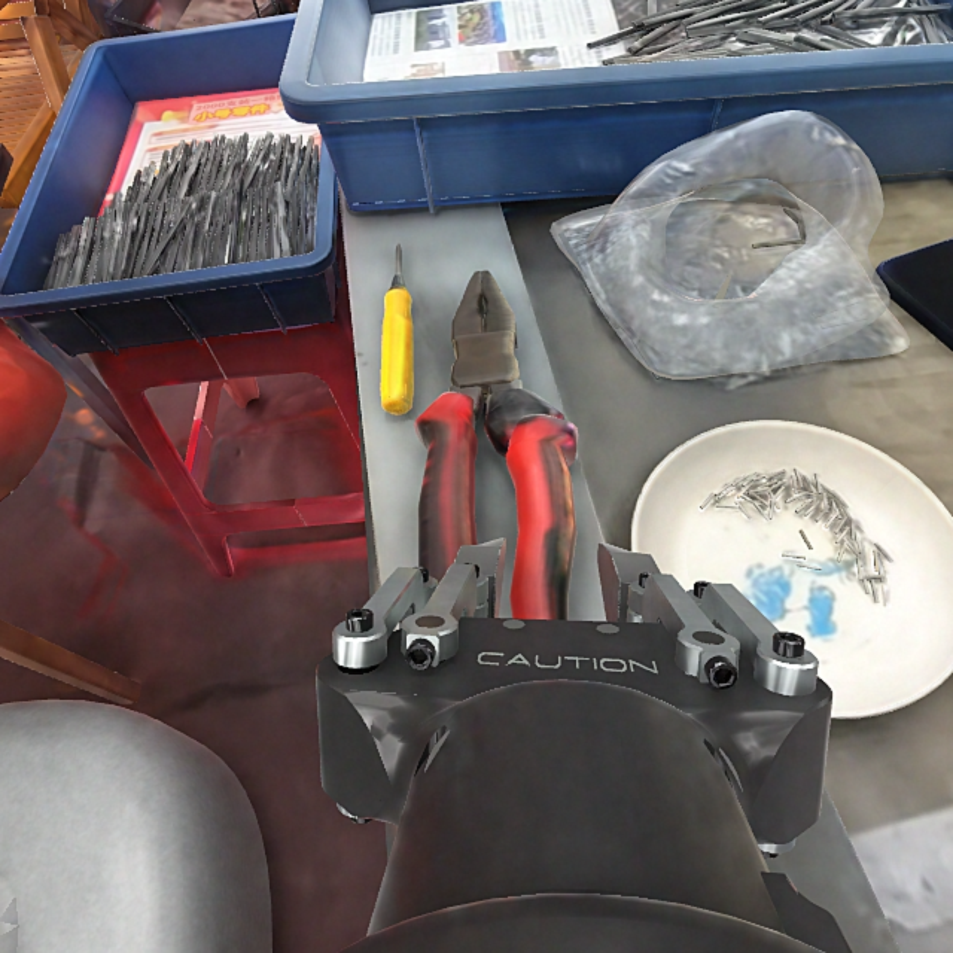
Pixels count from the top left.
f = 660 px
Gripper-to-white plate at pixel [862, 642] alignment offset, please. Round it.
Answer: Roughly 12 cm right and 4 cm down.
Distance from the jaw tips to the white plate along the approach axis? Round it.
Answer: 1 cm or so.
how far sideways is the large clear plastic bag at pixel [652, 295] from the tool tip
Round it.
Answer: Something like 5 cm right.
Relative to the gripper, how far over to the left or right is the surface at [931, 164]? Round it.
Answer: 21 cm right or so.
